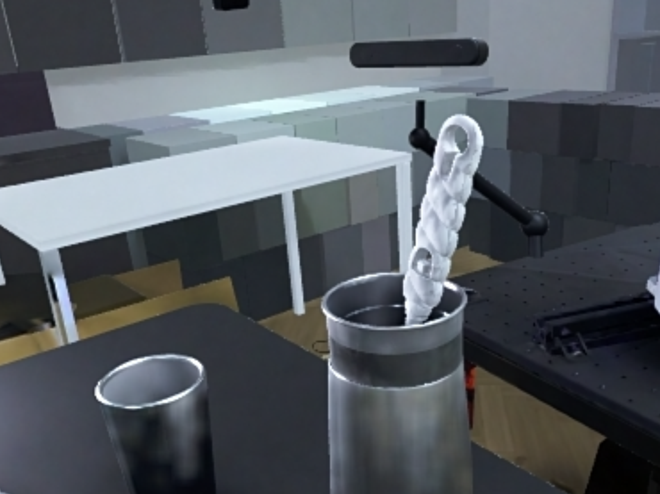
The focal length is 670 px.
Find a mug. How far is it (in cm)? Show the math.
Location: (150, 418)
Edge pixels: (114, 447), (211, 439)
Size in the image = √((211 − 114)² + (447 − 439)²) = 97 px
True size ≈ 7.5 cm
Distance = focal length × true size / size in the image = 670 × 7.5 / 97 = 51.8 cm
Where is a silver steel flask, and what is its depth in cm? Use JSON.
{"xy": [414, 387], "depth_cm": 36.0}
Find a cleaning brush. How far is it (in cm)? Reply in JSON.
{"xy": [441, 207], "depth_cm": 31.4}
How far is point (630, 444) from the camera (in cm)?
58.2
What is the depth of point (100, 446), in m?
0.673
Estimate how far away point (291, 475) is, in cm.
61.0
